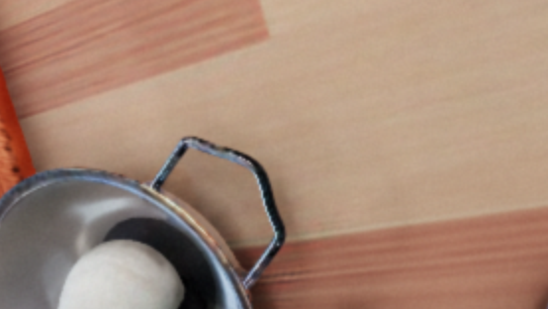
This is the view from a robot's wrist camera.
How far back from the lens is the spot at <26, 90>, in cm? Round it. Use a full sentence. From where the picture was taken, the spot at <26, 90> is about 16 centimeters away.
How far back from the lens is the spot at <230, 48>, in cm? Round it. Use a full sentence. From where the picture was taken, the spot at <230, 48> is about 13 centimeters away.
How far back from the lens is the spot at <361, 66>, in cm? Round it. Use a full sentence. From where the picture was taken, the spot at <361, 66> is about 12 centimeters away.
